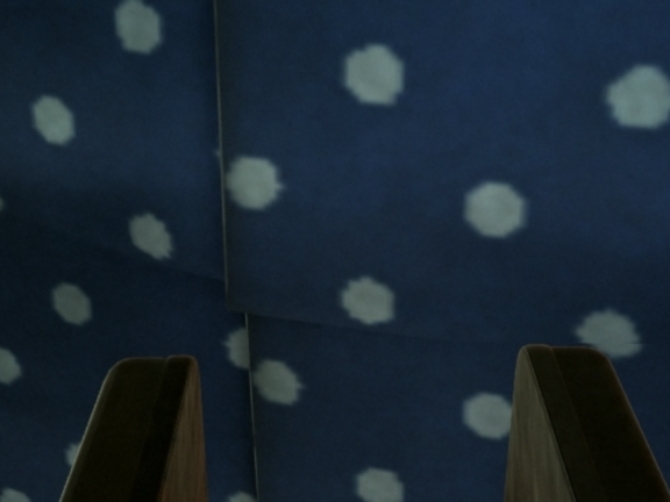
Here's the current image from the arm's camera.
What's the distance from my viewpoint to the spot at (627, 432)? In inches, please. -> 2.5 in
How much is the distance from the spot at (455, 341) to the spot at (478, 425)? In inches, please. -> 0.6 in
camera to the spot at (626, 222) distance pls
In inches, please. -> 5.6 in
Between the spot at (644, 159) and the spot at (279, 322), which is nearer the lens? -> the spot at (644, 159)
Depth to the spot at (455, 341), please. In inches, please. -> 6.3 in
So how far away from us is the spot at (400, 192) in this picture? In inches, please. -> 5.8 in
How far does the camera sit from the spot at (478, 425)? In inches, please. -> 6.5 in
